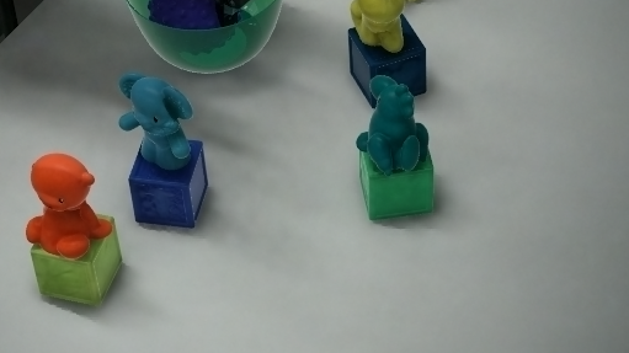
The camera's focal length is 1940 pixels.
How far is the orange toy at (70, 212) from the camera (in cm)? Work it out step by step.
True span ≈ 8.3 cm
Opposite edges: (66, 258), (75, 158)
Span in pixels = √((75 - 66)² + (258 - 158)²) = 100 px
Distance = focal length × true span / span in pixels = 1940 × 8.3 / 100 = 161.0 cm
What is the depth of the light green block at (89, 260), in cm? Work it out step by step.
True span ≈ 7.6 cm
Opposite edges: (35, 273), (121, 253)
Span in pixels = √((121 - 35)² + (273 - 253)²) = 88 px
Distance = focal length × true span / span in pixels = 1940 × 7.6 / 88 = 167.5 cm
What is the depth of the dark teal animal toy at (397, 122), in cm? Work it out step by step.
True span ≈ 7.6 cm
Opposite edges: (385, 174), (406, 86)
Span in pixels = √((406 - 385)² + (174 - 86)²) = 90 px
Distance = focal length × true span / span in pixels = 1940 × 7.6 / 90 = 163.8 cm
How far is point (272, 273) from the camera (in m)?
1.615
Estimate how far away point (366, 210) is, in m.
1.658
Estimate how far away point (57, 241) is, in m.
1.566
